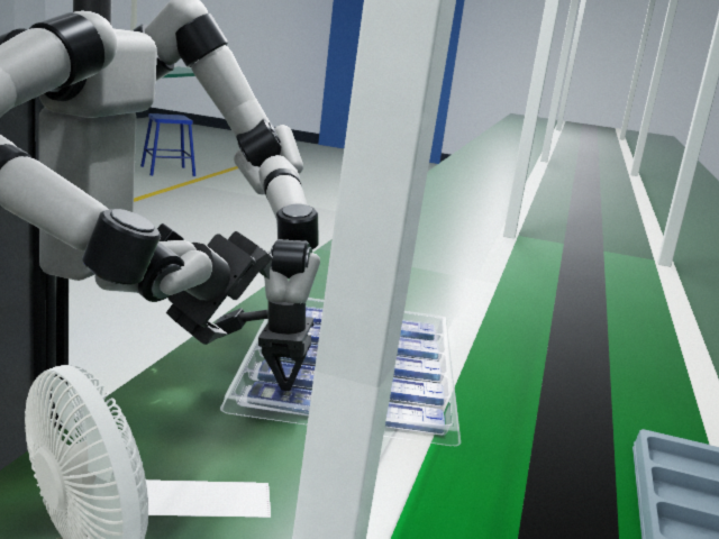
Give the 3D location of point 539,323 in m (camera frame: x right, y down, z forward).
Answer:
(0.382, 0.115, 1.647)

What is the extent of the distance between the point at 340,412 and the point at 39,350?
3.271 feet

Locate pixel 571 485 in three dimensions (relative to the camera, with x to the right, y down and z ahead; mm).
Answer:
(284, 291, 1046)

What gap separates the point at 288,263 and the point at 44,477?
58.8cm

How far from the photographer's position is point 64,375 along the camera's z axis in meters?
0.57

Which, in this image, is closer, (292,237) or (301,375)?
(292,237)

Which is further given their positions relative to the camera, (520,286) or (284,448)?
(520,286)

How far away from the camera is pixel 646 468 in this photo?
3.452 ft

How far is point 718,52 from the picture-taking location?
2.06m

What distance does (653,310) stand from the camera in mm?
1832

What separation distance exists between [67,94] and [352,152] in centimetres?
79.4

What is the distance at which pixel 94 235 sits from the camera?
762mm

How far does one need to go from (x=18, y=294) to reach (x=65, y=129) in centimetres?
34.1

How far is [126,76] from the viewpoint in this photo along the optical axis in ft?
4.09

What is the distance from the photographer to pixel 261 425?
1.10m

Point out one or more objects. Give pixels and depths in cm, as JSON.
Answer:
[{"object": "desk fan", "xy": [93, 492], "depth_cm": 58.8}, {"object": "grey post", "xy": [380, 180], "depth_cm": 53.5}, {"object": "white label sheet", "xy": [174, 503], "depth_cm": 89.6}]

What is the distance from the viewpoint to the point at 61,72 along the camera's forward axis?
3.284 feet

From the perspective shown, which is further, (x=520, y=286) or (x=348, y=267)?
(x=520, y=286)
